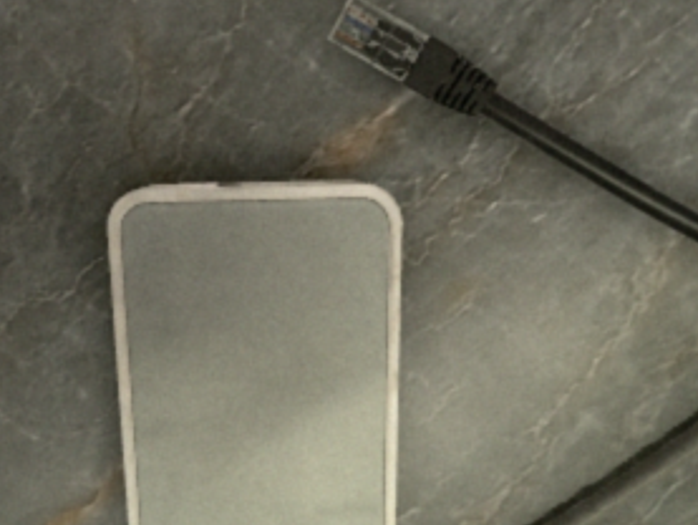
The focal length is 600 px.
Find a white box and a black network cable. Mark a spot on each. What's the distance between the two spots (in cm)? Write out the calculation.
White box: at (273, 410), depth ~ 15.0 cm
Black network cable: at (376, 39), depth ~ 14.4 cm
Difference across the image ~ 9.3 cm
Depth difference = 15.0 - 14.4 = 0.6 cm
Total distance = sqrt(difference across the image**2 + depth difference**2) = sqrt(9.3**2 + 0.6**2) = 9.3 cm
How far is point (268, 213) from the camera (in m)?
0.141
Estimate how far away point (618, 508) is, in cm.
18.2
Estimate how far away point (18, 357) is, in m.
0.169
